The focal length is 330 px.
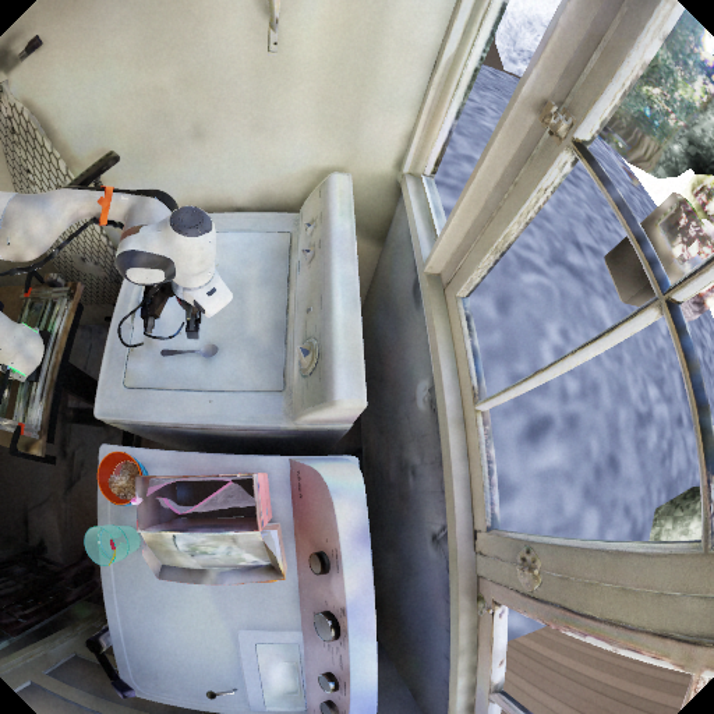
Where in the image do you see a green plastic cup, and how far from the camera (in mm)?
[102,550], 484 mm

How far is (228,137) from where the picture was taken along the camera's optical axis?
74.4 centimetres

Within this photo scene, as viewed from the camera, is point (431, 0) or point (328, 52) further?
point (328, 52)

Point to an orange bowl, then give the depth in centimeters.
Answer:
[110,467], 59.3 centimeters

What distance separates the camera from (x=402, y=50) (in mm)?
542

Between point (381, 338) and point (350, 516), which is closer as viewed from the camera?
point (350, 516)

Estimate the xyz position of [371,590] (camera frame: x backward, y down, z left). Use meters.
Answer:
(-0.507, 0.434, -0.027)

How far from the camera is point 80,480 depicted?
1.288 meters

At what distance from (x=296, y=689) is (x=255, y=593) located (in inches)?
11.84

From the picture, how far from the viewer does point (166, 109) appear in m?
0.609

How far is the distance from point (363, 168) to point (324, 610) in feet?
3.791

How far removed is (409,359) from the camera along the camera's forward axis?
3.113ft

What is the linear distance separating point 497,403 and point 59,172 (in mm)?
1350

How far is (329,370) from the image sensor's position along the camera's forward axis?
641mm

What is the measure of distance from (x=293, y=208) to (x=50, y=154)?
0.868m

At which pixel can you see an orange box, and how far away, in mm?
(209, 540), 453 mm

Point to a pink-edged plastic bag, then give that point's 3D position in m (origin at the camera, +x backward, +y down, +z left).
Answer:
[193, 501], at (-0.623, 0.320, 0.363)

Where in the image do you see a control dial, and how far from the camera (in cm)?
(322, 624), 49.2 cm

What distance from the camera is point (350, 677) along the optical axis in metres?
0.420

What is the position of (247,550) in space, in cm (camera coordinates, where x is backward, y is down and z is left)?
(-47.4, 32.8, 18.6)

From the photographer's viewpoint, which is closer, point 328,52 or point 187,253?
point 187,253

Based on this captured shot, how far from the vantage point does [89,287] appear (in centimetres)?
112.1
